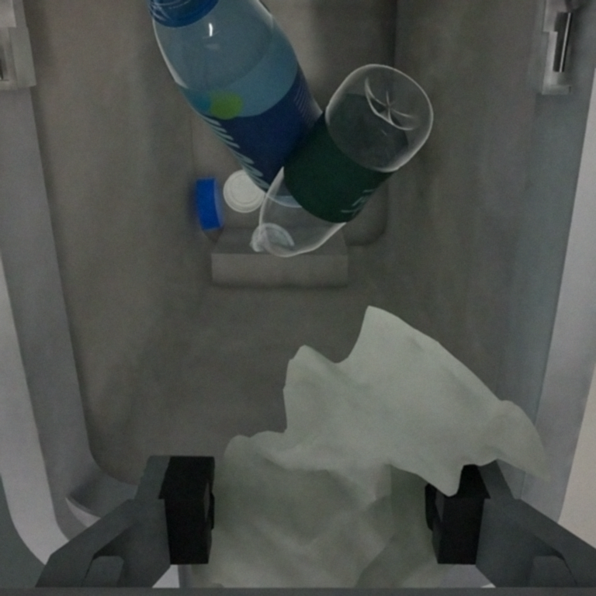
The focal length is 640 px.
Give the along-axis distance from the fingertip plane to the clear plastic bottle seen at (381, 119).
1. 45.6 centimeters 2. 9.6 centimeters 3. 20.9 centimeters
3
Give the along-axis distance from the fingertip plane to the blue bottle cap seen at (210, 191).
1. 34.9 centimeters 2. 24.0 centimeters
1
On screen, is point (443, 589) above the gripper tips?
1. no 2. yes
1
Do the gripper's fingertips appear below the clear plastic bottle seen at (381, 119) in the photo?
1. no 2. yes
2
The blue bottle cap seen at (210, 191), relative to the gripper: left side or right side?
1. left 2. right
1
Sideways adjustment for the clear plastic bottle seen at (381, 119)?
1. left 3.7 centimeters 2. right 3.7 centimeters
2
